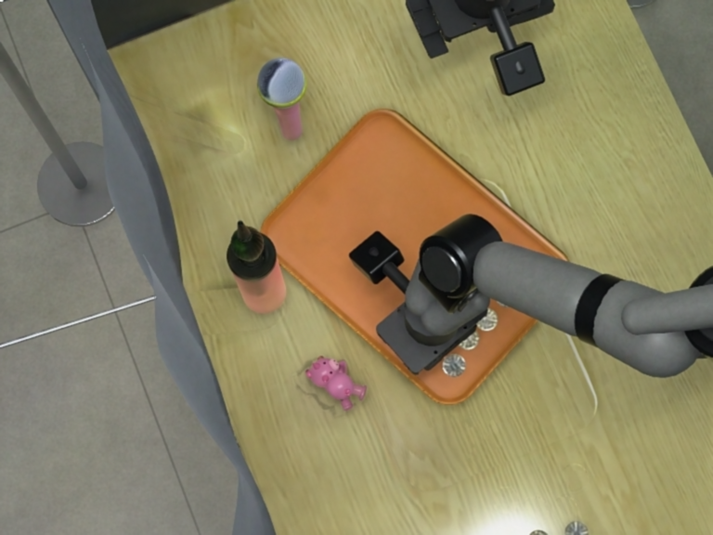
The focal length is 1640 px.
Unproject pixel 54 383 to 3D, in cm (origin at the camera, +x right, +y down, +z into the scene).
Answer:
(-47.0, 18.0, 254.6)

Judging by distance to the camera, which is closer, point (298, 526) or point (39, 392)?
point (298, 526)

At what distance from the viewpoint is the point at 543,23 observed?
188.0 cm

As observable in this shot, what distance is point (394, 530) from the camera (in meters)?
1.741

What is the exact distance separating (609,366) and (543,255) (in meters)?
0.350

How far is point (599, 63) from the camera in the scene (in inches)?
73.47

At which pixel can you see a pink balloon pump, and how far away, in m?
(263,287), 1.692 m

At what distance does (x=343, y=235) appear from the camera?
1821mm

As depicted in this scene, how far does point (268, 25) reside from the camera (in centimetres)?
188.9

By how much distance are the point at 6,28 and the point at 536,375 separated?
1305 millimetres

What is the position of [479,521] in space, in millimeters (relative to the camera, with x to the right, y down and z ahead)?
(131, 270, 1740)

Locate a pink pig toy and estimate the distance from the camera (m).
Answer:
(330,371), 1.759 m

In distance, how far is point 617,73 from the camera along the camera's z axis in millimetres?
1862

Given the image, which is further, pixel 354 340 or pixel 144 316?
pixel 144 316

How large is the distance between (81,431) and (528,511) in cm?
99.2

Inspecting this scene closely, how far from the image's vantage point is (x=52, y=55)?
8.802 ft

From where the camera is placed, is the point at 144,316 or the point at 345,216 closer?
the point at 345,216

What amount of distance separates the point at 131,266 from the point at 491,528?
1026 mm

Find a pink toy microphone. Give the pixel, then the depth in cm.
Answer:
(283, 80), 168.2 cm

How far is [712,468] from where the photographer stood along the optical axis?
5.734 feet
